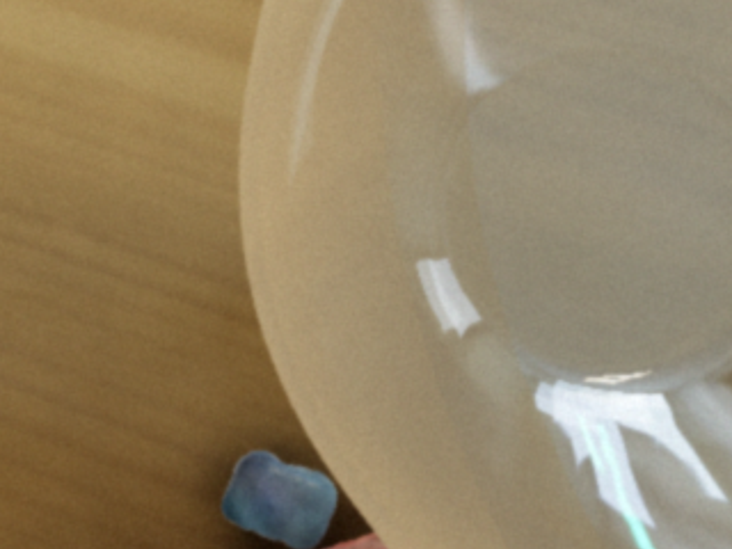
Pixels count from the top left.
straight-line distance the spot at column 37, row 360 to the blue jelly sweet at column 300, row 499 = 44 millimetres
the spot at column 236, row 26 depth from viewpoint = 123 millimetres
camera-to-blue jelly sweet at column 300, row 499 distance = 116 millimetres
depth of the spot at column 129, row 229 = 122 millimetres
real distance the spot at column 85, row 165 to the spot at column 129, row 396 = 34 millimetres
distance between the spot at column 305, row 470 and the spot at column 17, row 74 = 71 millimetres
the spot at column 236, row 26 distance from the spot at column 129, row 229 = 33 millimetres
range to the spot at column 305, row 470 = 120 millimetres
